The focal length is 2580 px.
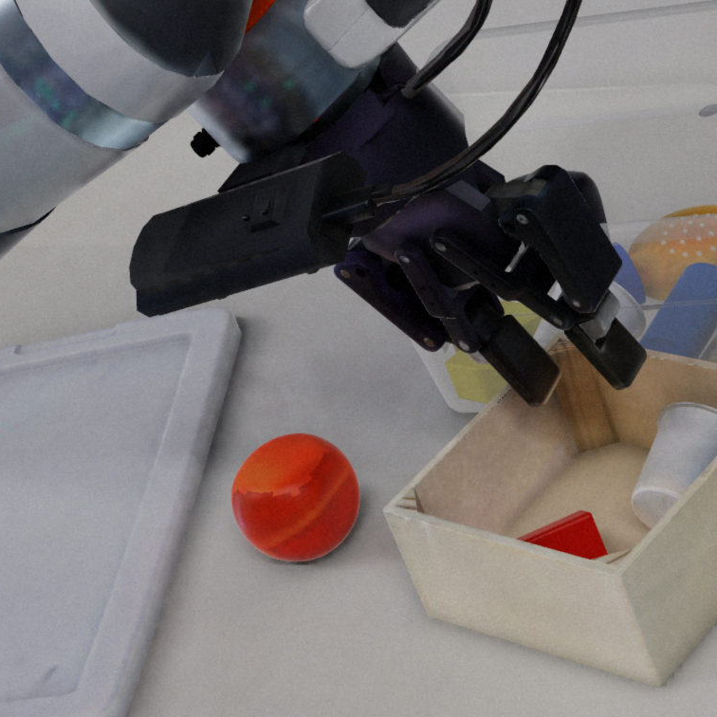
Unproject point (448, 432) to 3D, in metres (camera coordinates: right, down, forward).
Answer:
(0.044, 0.036, 1.266)

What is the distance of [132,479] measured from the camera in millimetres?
1309

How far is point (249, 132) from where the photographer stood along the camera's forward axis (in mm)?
1011

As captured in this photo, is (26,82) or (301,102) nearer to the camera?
(26,82)

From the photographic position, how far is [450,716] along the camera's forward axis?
1.096 metres

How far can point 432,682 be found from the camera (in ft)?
3.666

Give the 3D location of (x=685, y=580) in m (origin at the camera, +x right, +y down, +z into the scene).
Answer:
(0.135, 0.092, 1.066)

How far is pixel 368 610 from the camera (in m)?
1.173

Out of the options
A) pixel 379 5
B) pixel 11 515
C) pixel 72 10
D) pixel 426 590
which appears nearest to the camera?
pixel 72 10

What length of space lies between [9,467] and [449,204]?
1.320 ft

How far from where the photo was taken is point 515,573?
3.549 ft

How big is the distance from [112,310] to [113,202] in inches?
5.07

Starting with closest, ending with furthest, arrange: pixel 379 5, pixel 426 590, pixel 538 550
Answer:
1. pixel 379 5
2. pixel 538 550
3. pixel 426 590

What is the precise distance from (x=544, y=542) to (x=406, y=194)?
0.235 metres

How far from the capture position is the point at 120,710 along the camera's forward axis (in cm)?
116.3

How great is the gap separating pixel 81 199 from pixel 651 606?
2.140ft

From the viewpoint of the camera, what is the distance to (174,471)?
51.00 inches

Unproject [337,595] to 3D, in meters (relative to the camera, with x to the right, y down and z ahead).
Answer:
(-0.010, 0.109, 1.190)

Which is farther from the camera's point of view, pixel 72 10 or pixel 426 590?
pixel 426 590

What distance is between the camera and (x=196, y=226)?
1014mm

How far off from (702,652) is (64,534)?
0.360 metres

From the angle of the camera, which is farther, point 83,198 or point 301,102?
point 83,198

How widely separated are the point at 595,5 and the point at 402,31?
47.9 cm
